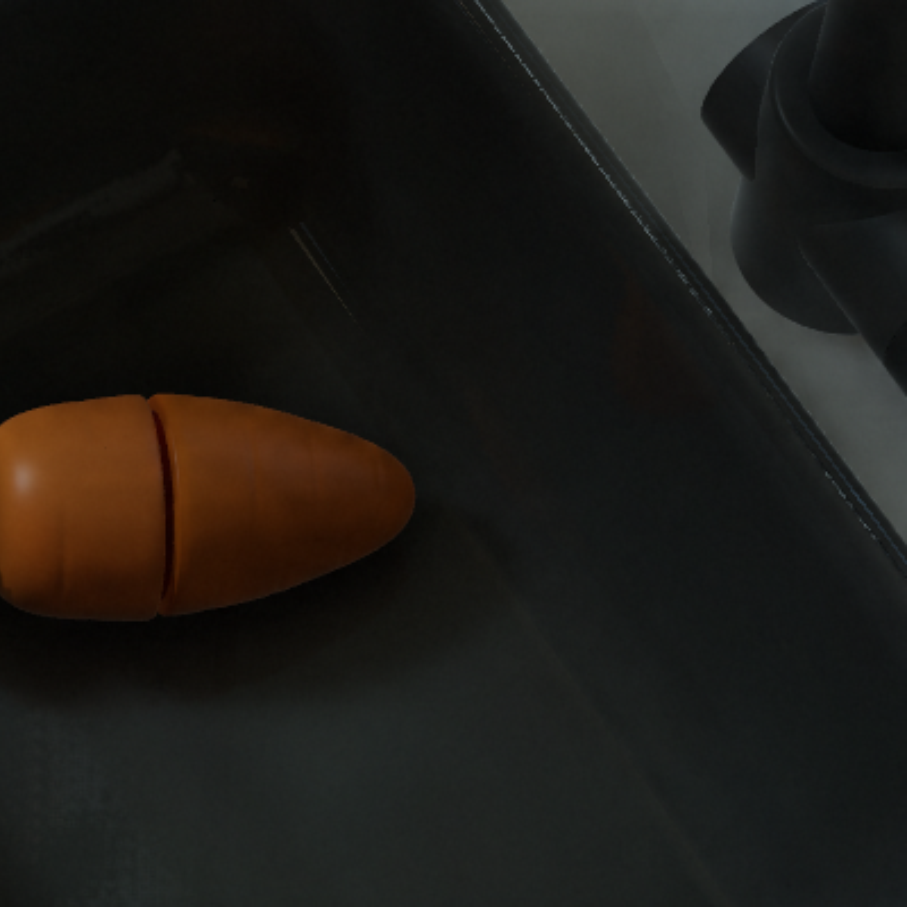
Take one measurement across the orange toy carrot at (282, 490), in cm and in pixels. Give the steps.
Actual size ≈ 2.9 cm
Edges: (279, 410), (287, 589)
Size in pixels = sqrt((287 - 279)^2 + (589 - 410)^2) = 179 px
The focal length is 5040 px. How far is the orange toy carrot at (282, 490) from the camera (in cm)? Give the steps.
Distance = focal length * actual size / size in pixels = 5040 * 2.9 / 179 = 81.7 cm
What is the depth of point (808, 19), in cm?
77.1
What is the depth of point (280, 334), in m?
0.866
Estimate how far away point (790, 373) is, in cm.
79.9
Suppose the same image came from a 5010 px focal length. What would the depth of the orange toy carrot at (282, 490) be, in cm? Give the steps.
Distance = focal length * actual size / size in pixels = 5010 * 2.9 / 179 = 81.2 cm
